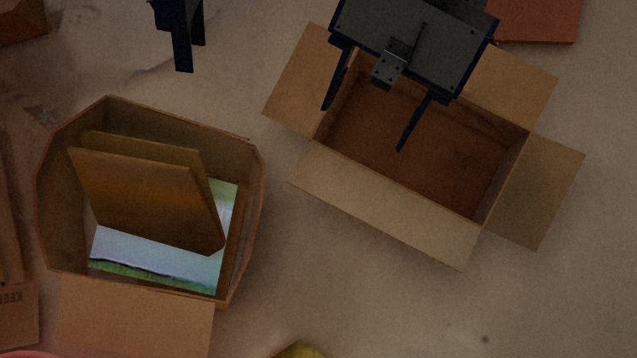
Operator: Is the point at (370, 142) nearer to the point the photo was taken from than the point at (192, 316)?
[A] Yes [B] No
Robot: [B] No
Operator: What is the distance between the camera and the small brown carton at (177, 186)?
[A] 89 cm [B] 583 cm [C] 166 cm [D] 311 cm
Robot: [C] 166 cm
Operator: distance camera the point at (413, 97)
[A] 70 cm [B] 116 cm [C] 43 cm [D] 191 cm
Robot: [D] 191 cm
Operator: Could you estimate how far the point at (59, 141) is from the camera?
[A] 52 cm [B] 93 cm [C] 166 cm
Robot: [C] 166 cm
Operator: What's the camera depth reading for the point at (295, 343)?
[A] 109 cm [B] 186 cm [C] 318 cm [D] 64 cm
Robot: [B] 186 cm
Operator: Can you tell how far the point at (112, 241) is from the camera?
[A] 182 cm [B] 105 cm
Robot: [A] 182 cm
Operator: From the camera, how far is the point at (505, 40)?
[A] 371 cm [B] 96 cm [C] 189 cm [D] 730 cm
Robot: [C] 189 cm
